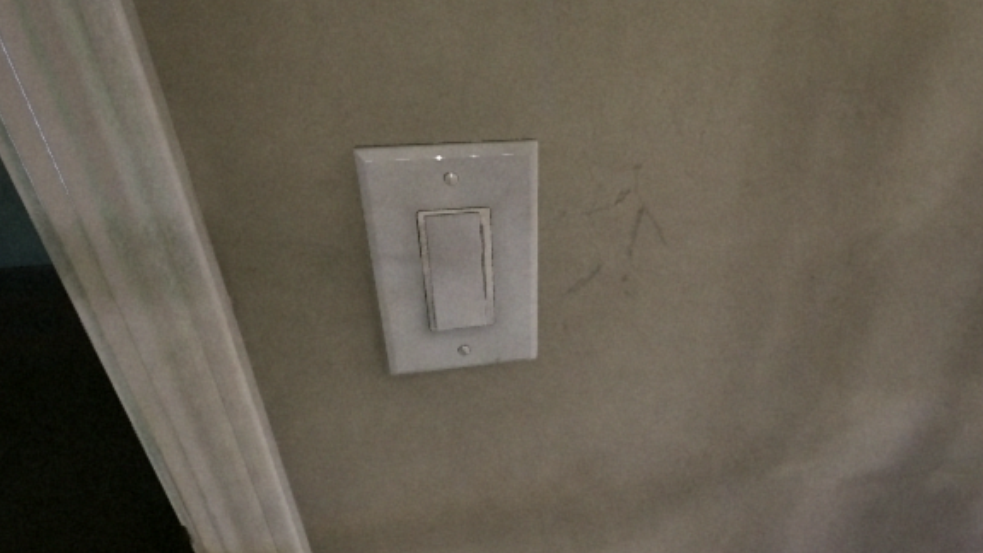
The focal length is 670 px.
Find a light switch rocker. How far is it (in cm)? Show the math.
Pixel: (444, 263)
Edge pixels: (430, 273), (482, 267)
Size in pixels = √((482 − 430)² + (273 − 267)²) = 52 px
Actual size ≈ 2.5 cm
Distance = focal length × actual size ÷ size in pixels = 670 × 2.5 ÷ 52 = 32.2 cm
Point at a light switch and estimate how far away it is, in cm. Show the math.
Pixel: (420, 173)
Edge pixels: (372, 259), (537, 253)
Size in pixels = √((537 − 372)² + (259 − 253)²) = 165 px
Actual size ≈ 7.7 cm
Distance = focal length × actual size ÷ size in pixels = 670 × 7.7 ÷ 165 = 31.3 cm
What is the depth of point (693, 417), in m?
0.426
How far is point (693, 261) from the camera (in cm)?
35.5
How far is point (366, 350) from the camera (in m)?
0.344
